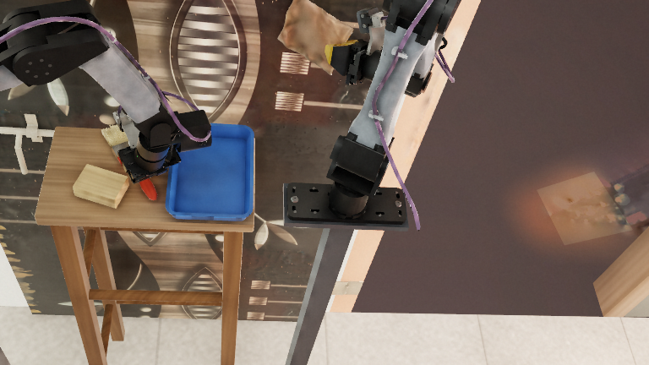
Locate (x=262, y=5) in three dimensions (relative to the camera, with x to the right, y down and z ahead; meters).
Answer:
(-0.121, -0.344, 1.329)

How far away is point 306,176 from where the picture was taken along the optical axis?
5.859ft

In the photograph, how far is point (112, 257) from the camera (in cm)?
208.6

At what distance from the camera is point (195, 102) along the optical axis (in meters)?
1.54

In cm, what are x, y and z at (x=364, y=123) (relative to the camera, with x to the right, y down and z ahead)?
(6.0, -8.7, 101.6)

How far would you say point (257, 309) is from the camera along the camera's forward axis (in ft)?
7.93

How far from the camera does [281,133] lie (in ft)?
5.39

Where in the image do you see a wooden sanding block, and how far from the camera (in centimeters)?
(110, 196), 131.9 centimeters

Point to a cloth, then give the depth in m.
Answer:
(319, 29), 1.305 m

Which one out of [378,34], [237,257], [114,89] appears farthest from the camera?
[237,257]

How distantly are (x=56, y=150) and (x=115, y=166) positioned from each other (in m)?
0.13

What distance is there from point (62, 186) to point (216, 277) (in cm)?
92.7

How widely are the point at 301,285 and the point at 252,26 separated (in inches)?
44.15

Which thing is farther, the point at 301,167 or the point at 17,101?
the point at 301,167

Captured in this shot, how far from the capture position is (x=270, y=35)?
139.1cm

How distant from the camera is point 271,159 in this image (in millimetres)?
1722

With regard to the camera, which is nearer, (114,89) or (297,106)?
(114,89)

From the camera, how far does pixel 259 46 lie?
4.638 ft

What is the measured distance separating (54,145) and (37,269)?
0.87 meters
